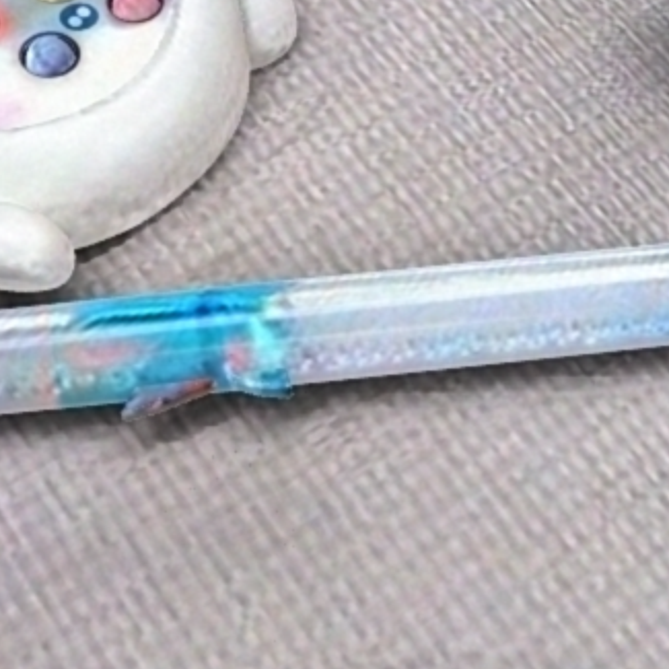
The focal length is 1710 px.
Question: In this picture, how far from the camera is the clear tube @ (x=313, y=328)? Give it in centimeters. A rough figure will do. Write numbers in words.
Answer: Sixty-eight centimetres

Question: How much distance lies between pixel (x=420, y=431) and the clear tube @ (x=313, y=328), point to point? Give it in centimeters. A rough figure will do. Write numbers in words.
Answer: Six centimetres

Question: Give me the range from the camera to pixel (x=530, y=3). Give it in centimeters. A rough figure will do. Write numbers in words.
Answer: Eighty-two centimetres

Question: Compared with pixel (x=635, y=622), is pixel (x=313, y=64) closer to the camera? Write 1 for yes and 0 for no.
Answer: 0

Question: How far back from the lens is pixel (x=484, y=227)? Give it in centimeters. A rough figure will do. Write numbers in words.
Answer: Seventy-five centimetres

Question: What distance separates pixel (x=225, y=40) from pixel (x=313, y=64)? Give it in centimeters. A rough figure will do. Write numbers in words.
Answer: Five centimetres

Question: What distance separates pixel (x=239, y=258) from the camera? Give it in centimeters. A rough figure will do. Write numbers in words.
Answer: Seventy-five centimetres

